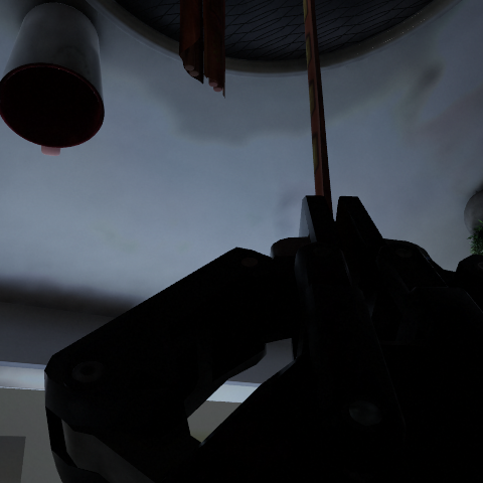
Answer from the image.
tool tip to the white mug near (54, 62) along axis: 27.1 cm
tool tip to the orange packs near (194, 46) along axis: 12.0 cm
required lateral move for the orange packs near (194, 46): left
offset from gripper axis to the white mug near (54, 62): 17.3 cm to the left; 1.7 cm up
